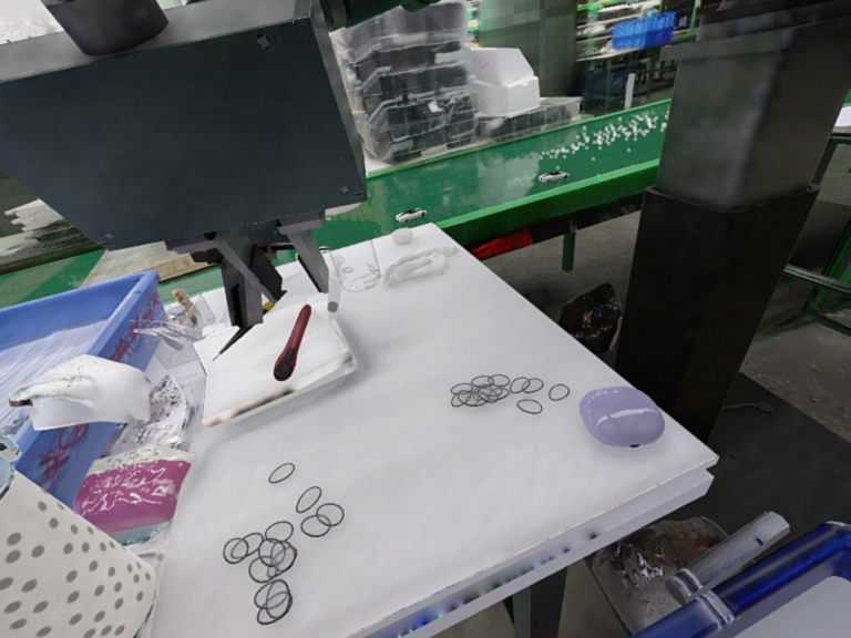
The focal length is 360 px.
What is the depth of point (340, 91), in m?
0.170
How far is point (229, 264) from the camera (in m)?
0.380
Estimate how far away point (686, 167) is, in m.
0.456
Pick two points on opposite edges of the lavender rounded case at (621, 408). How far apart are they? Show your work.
Actual span ≈ 4.8 cm
Edges: (621, 386), (621, 447)
Span in the image = 447 − 386 = 61 px
